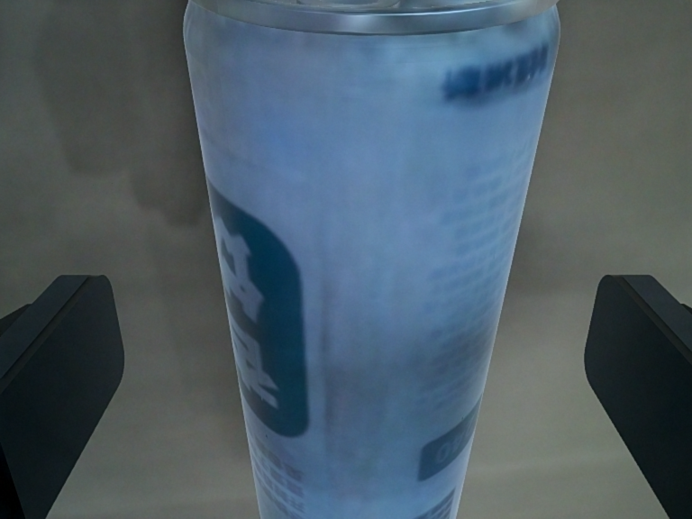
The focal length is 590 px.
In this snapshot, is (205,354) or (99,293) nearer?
(99,293)

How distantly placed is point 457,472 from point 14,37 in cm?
12.2

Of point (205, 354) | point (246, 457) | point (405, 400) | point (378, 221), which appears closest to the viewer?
point (378, 221)

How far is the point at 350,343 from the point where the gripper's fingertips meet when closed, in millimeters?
24

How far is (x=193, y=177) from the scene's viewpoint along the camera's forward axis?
13.0cm

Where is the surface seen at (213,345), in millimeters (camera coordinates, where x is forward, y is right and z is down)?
(162, -36, 24)

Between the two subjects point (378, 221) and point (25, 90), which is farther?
point (25, 90)

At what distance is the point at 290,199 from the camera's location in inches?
2.94

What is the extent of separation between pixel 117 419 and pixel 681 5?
0.18 meters

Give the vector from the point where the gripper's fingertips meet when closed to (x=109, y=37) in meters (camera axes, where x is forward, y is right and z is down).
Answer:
(0.000, -0.046, -0.051)

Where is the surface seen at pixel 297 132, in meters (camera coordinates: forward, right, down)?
(0.069, -0.006, -0.015)

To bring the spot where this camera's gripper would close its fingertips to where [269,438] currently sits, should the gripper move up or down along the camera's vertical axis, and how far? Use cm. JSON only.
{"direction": "down", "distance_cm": 2.6}

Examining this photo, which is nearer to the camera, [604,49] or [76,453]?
[76,453]

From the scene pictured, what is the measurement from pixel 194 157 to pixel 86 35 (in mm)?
30

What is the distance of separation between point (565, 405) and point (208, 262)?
0.372 ft

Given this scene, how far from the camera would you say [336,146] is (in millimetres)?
68

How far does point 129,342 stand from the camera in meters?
0.16

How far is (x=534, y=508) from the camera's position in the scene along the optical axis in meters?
0.21

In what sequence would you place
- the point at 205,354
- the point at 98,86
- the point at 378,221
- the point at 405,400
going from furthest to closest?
the point at 205,354, the point at 98,86, the point at 405,400, the point at 378,221

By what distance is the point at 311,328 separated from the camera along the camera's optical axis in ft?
0.29

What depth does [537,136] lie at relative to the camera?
0.08m

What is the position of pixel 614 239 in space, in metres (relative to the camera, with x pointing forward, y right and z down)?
(0.140, 0.064, -0.005)

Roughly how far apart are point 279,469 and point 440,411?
36 mm

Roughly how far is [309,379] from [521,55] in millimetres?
57

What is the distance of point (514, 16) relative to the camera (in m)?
0.07

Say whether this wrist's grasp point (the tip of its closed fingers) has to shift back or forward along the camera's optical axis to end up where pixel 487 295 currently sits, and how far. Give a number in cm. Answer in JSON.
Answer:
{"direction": "back", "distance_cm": 2.0}

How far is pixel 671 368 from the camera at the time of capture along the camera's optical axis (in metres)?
0.08
